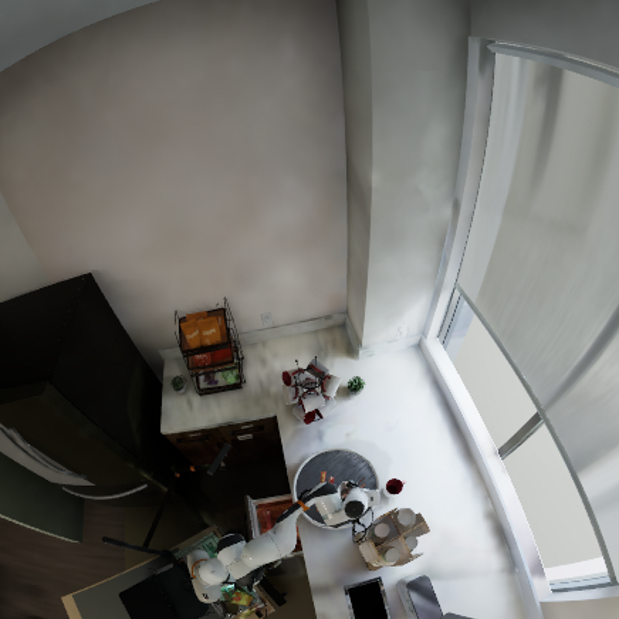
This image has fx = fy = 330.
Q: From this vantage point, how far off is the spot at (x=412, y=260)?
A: 5.4 feet
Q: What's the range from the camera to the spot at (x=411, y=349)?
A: 7.0 feet
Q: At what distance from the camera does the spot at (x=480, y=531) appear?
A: 4.1 feet
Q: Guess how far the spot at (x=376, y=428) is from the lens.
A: 5.8 feet
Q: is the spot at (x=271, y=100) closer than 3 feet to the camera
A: Nope
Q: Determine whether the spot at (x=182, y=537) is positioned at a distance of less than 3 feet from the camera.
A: Nope
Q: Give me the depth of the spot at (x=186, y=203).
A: 4.8 feet
